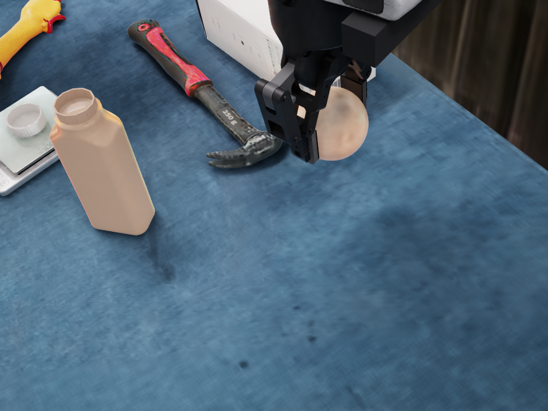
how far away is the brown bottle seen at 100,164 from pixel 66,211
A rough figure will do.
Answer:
approximately 13 cm
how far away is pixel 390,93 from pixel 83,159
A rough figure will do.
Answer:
approximately 35 cm
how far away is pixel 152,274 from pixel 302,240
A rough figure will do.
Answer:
approximately 15 cm
